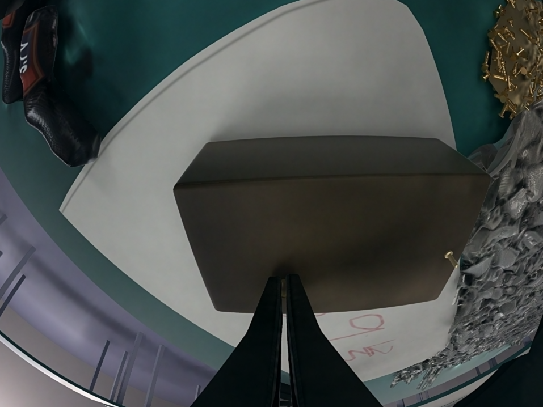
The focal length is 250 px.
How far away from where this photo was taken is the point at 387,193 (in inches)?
3.05

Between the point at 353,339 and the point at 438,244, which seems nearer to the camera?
the point at 438,244

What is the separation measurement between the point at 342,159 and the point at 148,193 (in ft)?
0.35

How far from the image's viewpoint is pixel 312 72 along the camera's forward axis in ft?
0.32

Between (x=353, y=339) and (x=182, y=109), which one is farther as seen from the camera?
(x=353, y=339)

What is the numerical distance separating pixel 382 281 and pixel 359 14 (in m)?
0.12

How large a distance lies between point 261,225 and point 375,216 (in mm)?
40

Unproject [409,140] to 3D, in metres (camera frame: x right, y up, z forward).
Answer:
(0.067, 0.030, 0.104)

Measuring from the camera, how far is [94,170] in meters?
0.12

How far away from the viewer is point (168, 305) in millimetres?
194

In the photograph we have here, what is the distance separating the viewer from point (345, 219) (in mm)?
83

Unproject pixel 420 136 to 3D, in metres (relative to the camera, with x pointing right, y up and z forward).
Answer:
(0.078, 0.035, 0.111)

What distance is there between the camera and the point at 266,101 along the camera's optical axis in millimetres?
106

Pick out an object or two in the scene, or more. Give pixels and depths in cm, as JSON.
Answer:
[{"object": "dark brown block", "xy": [331, 230], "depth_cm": 8.6}]

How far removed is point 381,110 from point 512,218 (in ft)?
0.46

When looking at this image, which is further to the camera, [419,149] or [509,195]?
[509,195]

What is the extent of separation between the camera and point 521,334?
333 mm

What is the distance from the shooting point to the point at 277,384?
0.244 ft
